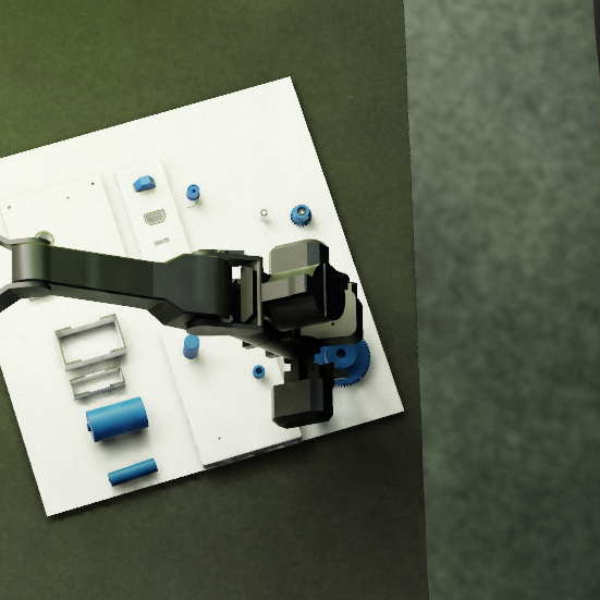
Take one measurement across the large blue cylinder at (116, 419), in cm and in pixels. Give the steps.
Physical size: about 6.2 cm
Endpoints: (87, 428), (145, 411)
Size in the image = sqrt((145 - 87)^2 + (428 - 411)^2) = 60 px
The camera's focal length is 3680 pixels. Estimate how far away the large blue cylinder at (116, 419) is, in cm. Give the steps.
Depth = focal length * physical size / size in the image = 3680 * 6.2 / 60 = 380.3 cm
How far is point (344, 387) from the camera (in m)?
3.776
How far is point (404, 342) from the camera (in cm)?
380.1
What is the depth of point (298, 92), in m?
3.882
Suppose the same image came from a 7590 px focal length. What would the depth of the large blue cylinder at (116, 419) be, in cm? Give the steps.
Depth = focal length * physical size / size in the image = 7590 * 6.2 / 60 = 784.3 cm
